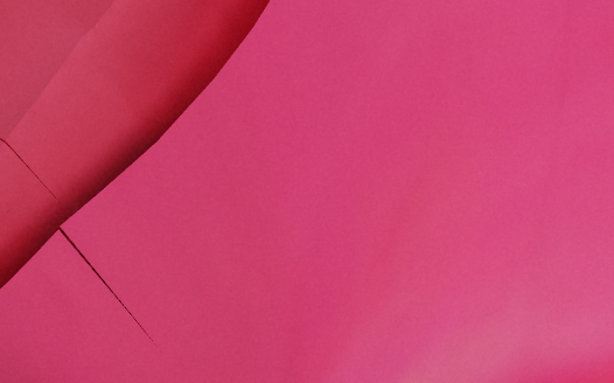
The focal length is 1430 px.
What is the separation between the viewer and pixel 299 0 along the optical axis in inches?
3.63

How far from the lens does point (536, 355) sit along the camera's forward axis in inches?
5.19

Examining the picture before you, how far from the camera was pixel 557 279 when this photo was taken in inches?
5.06

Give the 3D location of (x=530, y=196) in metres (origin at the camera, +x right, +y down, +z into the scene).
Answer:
(0.019, 0.000, 0.120)

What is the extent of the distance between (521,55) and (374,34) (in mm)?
19

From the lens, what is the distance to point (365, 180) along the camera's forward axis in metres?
0.10

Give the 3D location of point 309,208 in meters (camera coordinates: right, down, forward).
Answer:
(0.000, 0.001, 0.090)

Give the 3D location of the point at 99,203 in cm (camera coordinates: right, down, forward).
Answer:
(-1.2, 0.1, 8.5)

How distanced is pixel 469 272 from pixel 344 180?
2.9 centimetres

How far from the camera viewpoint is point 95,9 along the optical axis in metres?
0.10

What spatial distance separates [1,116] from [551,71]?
45 mm

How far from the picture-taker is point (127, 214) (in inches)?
3.35

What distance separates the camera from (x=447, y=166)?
108mm

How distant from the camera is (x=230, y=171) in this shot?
87mm

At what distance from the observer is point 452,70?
0.10 metres
